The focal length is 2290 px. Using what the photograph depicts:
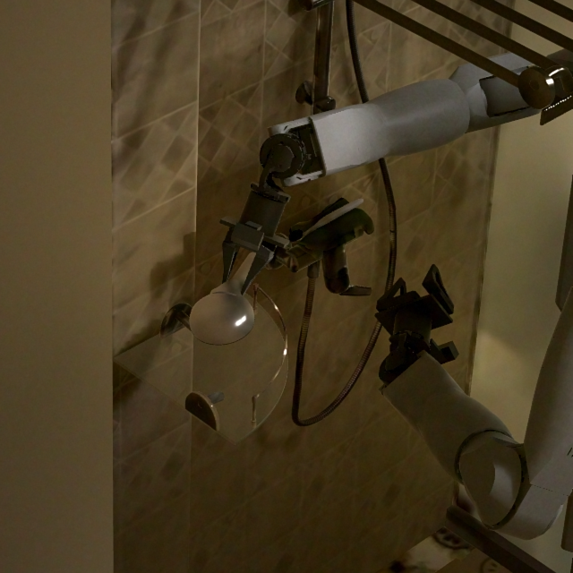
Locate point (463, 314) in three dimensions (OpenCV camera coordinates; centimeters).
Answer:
(34.3, 5.5, 444.1)

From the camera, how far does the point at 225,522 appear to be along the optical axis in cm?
417.0

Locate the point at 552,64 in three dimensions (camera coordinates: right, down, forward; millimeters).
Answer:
(308, -257, 2654)

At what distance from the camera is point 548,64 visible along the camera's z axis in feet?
8.71

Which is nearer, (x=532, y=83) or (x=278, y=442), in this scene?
(x=532, y=83)

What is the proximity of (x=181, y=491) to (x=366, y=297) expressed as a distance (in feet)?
2.02

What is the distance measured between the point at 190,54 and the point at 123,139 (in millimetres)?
155

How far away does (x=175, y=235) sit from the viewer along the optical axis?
3420mm

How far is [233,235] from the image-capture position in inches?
130.42

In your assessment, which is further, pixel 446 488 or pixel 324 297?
pixel 446 488

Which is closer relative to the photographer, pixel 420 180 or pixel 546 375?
pixel 546 375

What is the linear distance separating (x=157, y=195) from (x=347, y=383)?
926 mm

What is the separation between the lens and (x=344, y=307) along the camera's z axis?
4.13m

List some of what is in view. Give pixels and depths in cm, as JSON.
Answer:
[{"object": "glass corner shelf", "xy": [225, 397], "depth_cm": 338.3}, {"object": "mixer tap handle", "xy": [340, 285], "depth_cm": 389.8}, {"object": "metal shower hose", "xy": [299, 381], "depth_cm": 402.1}, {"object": "shower slide rail", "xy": [316, 94], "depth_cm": 370.4}]

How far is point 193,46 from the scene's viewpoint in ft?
10.66

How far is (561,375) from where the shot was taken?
2965mm

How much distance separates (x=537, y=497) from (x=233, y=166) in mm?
939

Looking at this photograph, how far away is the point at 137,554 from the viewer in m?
3.74
